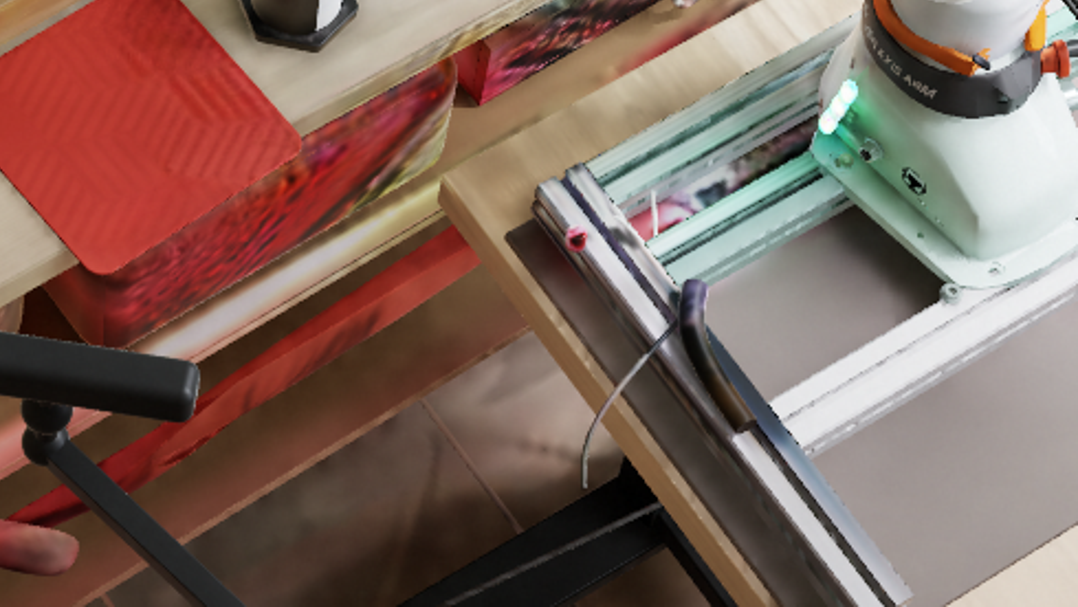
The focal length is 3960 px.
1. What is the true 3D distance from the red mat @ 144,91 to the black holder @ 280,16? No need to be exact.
0.1 m.
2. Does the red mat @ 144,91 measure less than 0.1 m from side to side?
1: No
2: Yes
1
